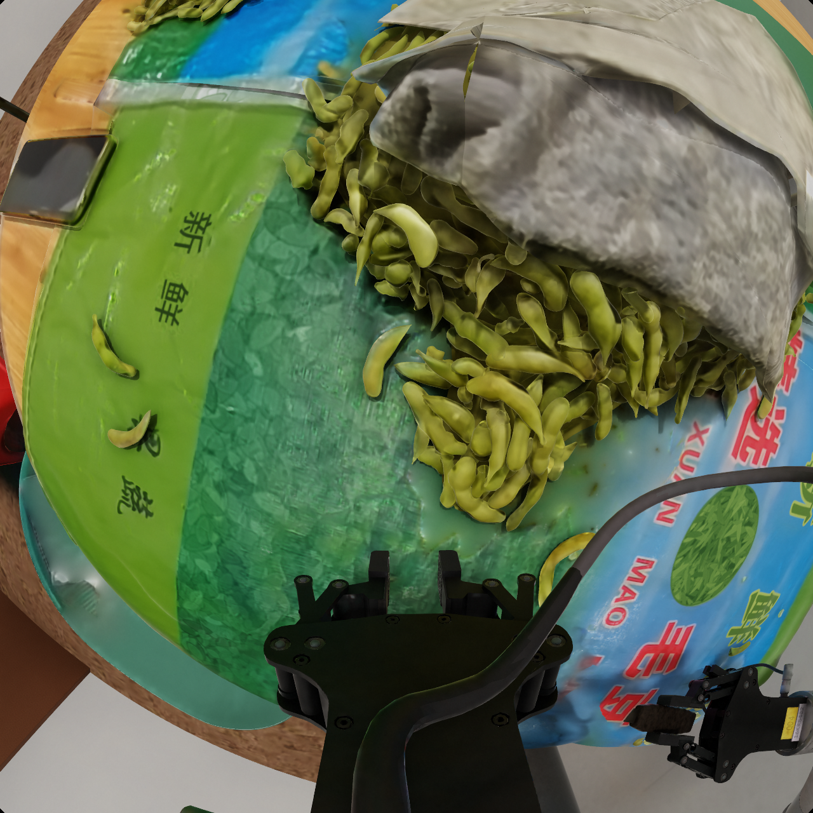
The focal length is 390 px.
From the fingertips, the distance to the black smartphone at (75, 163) comes to 15.3 inches.
For alignment with the pod at (120, 366), the direction of travel is left.
The straight-line distance between the gripper tips and the surface at (439, 235) is 5.8 inches.
Straight-line range from the fingertips to the surface at (261, 493): 4.7 inches.
To line the gripper up with the pod at (120, 366) in its own frame, it must move 3.6 inches up.
With respect to the fingers, the surface at (199, 61) is located on the left.
